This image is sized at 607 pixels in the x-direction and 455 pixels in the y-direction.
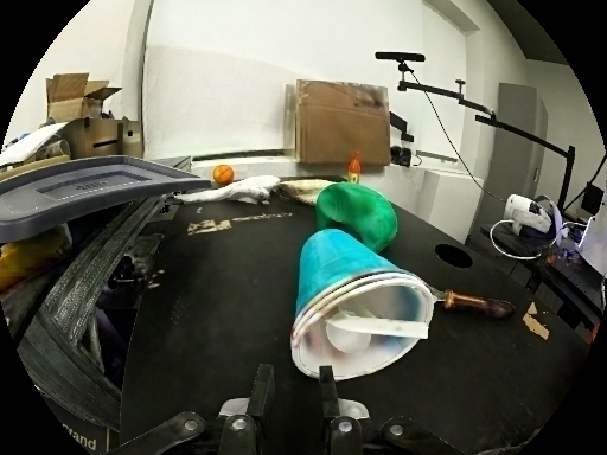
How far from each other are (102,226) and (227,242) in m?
0.17

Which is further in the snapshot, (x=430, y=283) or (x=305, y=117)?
(x=305, y=117)

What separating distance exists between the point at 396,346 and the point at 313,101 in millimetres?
970

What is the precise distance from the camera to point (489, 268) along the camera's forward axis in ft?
0.83

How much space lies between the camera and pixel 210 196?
1.478 ft

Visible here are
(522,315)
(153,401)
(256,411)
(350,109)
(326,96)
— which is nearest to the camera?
(256,411)

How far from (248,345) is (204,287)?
0.293ft

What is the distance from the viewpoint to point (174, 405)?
0.304ft

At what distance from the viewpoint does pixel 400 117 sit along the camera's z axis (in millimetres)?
1211

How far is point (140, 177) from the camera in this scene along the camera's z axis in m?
0.29

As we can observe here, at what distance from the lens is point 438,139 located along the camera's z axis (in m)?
1.45

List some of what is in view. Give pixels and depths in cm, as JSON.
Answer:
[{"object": "white cloth", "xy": [241, 192], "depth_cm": 42.6}, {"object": "grey-blue bin lid", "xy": [128, 173], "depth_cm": 28.9}, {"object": "blue cup", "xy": [333, 289], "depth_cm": 10.7}, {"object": "flat carton", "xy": [346, 110], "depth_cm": 91.7}]

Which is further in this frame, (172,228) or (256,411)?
(172,228)

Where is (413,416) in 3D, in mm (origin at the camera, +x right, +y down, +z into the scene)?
(76, 132, 94)

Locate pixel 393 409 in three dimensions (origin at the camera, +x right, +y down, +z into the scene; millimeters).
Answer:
(62, 127, 103)

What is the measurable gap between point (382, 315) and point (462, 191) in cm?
168.8

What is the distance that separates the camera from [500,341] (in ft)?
0.44

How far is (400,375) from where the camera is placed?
5.05 inches
